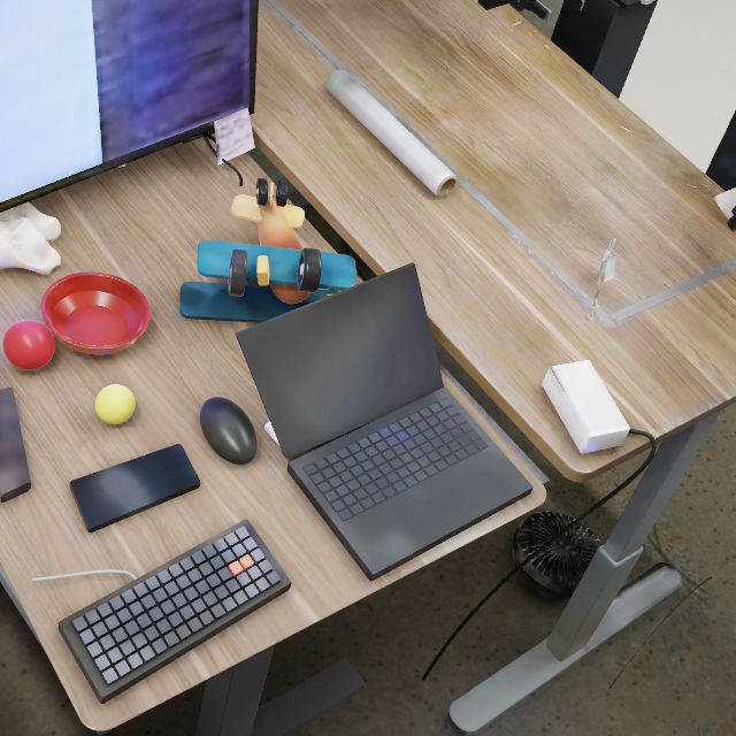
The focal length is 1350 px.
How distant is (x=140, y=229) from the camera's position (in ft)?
7.202

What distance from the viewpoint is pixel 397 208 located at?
229.2 centimetres

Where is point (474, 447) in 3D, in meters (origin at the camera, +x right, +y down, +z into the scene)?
(0.157, 0.118, 1.991)

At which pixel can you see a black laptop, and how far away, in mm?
(442, 465), 1957 mm

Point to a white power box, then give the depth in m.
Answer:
(568, 384), 2.023 m

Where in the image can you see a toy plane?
(288,289)

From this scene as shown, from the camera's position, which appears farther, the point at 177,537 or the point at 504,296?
the point at 504,296

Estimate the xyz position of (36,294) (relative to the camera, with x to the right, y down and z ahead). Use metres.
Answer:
(-0.507, -0.112, 2.056)

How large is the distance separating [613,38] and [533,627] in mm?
1289

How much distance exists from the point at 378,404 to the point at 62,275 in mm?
538

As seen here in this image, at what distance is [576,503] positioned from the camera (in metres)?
3.071

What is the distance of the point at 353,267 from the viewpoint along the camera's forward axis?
209.6 centimetres

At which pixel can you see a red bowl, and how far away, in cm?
(100,306), 206.1 cm

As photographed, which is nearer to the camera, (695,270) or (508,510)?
(508,510)

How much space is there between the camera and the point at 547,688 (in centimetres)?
273.2

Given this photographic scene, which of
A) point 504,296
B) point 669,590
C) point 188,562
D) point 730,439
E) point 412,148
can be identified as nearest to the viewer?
point 188,562

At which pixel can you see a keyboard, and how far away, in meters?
(117, 627), 1.682 meters

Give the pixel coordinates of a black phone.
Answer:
[143,482]

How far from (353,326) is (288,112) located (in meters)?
0.615

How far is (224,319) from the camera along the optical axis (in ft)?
6.850

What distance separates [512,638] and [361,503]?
1.032 m

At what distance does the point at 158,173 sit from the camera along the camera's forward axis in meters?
2.295

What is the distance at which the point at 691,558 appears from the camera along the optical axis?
119.15 inches
